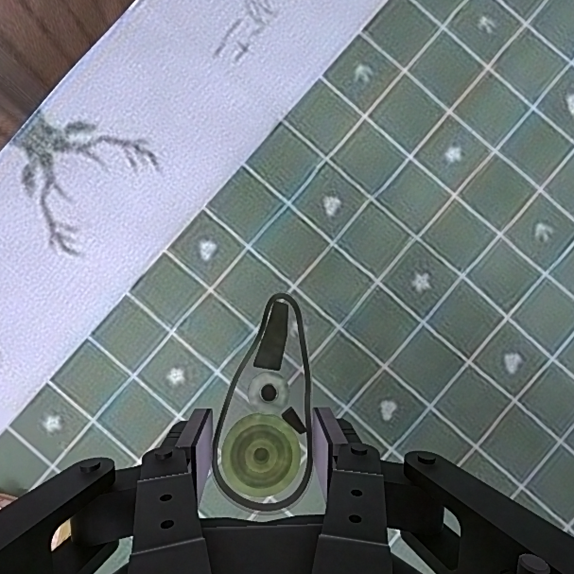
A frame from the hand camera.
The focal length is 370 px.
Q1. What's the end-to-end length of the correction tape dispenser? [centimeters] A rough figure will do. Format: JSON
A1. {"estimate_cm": 8}

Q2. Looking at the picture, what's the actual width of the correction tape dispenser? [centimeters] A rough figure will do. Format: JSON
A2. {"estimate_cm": 4}

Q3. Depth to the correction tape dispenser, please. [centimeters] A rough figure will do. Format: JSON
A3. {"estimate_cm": 15}

